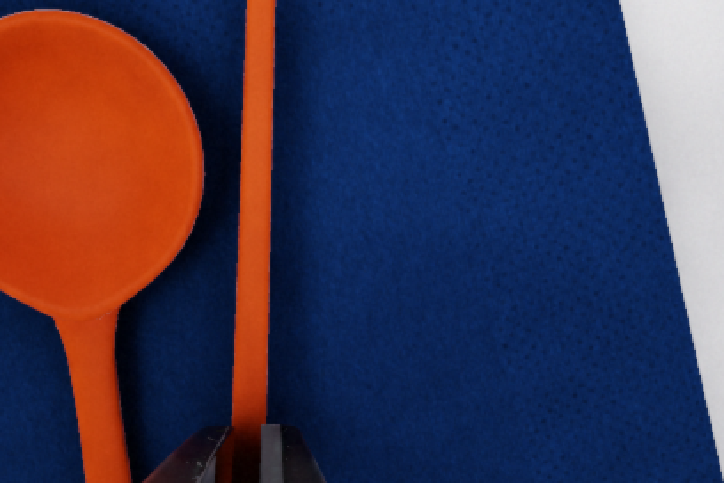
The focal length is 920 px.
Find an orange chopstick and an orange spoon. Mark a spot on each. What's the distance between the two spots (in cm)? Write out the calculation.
Orange chopstick: pixel (259, 182), depth ≈ 13.4 cm
Orange spoon: pixel (48, 132), depth ≈ 14.2 cm
Difference across the image ≈ 3.4 cm
Depth difference = 14.2 − 13.4 = 0.8 cm
Distance = √(difference across the image² + depth difference²) = √(3.4² + 0.8²) = 3.5 cm
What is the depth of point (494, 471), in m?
0.16
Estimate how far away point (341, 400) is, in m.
0.15
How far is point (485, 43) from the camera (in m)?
0.14
